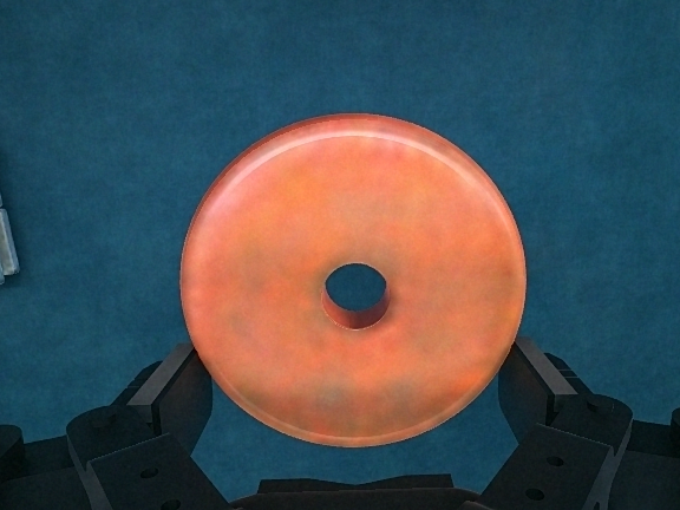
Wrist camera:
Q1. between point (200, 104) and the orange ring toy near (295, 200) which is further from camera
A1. point (200, 104)

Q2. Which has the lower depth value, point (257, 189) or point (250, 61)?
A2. point (257, 189)

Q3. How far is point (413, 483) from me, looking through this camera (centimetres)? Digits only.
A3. 8.3

